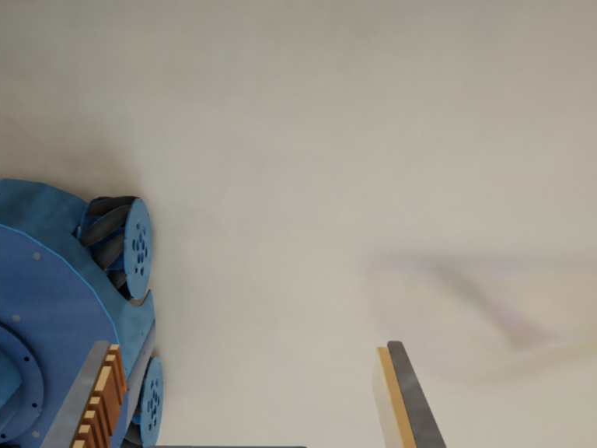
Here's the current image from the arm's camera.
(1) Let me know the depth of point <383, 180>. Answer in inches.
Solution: approximately 40.7 inches
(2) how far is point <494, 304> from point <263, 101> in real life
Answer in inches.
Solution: approximately 25.1 inches
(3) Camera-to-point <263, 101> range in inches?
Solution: approximately 38.4 inches
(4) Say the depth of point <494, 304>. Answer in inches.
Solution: approximately 44.4 inches
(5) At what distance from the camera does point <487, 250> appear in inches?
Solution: approximately 42.9 inches
